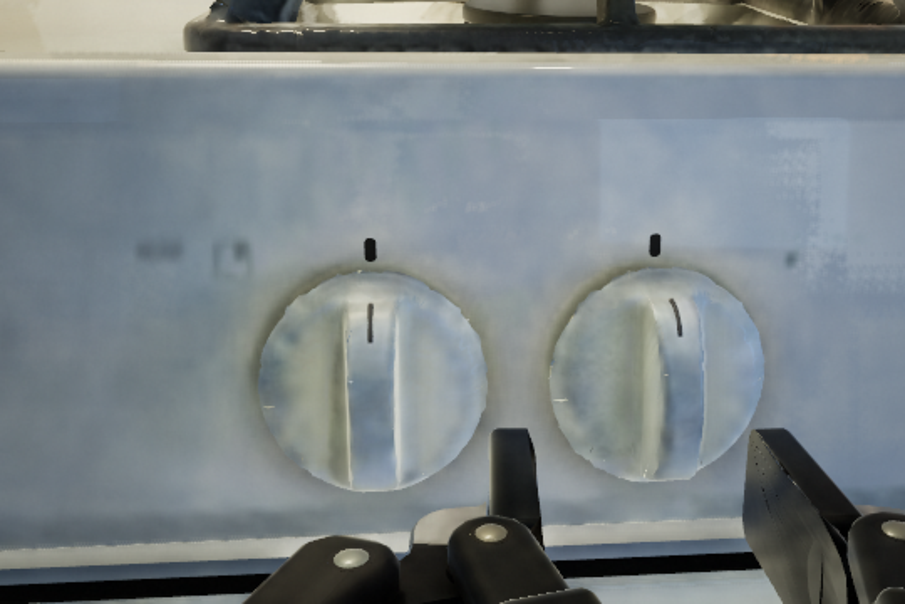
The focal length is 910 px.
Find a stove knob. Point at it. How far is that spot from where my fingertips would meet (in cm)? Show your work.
Where the fingertips would meet: at (636, 475), depth ≈ 17.1 cm
Stove knob: at (659, 371), depth ≈ 21.7 cm
Ahead = object depth - fingertip depth = 21.7 - 17.1 = 4.6 cm
Right of the fingertips ≈ 1.3 cm
Down from the fingertips ≈ -1.6 cm
Straight-line distance = √(ahead² + right² + down²) = √(4.6² + 1.3² + (-1.6)²) = 5.0 cm
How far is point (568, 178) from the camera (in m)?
0.232
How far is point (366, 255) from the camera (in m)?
0.232
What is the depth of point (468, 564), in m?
0.115
